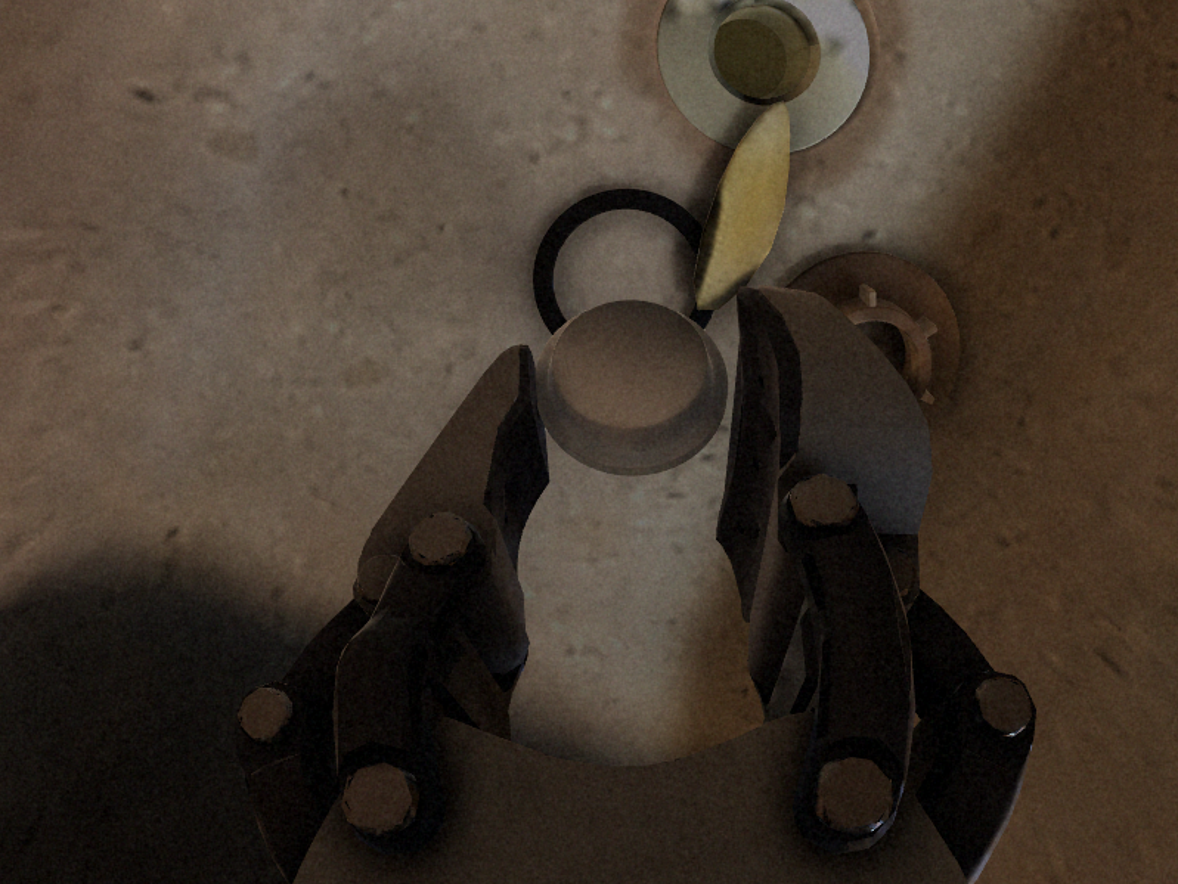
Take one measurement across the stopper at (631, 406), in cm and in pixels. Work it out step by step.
Real size ≈ 3.2 cm
Edge pixels: (631, 299), (631, 476)
Apparent size = 476 - 299 = 177 px
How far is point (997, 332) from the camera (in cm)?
19.1
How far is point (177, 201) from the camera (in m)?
0.157
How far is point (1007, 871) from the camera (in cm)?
16.5
